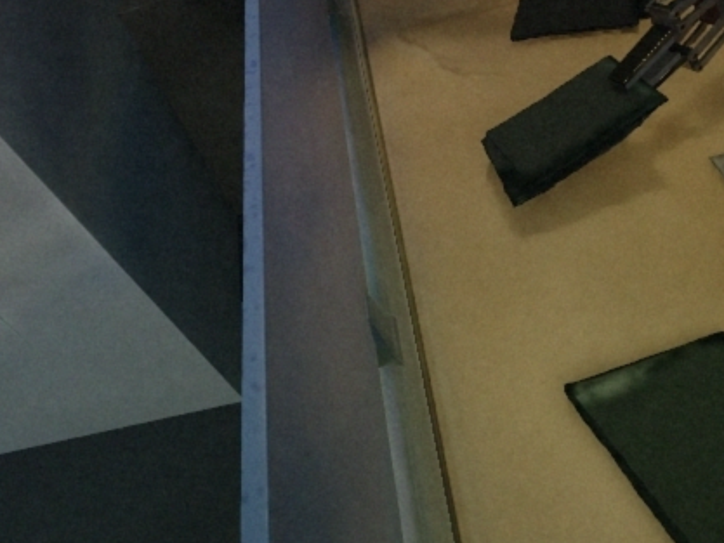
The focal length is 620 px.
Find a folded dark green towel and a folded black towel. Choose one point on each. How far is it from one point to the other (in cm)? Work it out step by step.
Folded dark green towel: at (580, 120), depth: about 61.8 cm
Folded black towel: at (599, 4), depth: about 84.3 cm
Offset in the image plane: about 23.0 cm
Depth offset = 84.3 - 61.8 = 22.5 cm
Total distance = sqrt(offset in the image plane^2 + depth offset^2) = sqrt(23.0^2 + 22.5^2) = 32.2 cm
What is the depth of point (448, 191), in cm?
73.9
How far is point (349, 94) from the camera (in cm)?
81.9
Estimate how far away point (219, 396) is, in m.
1.45
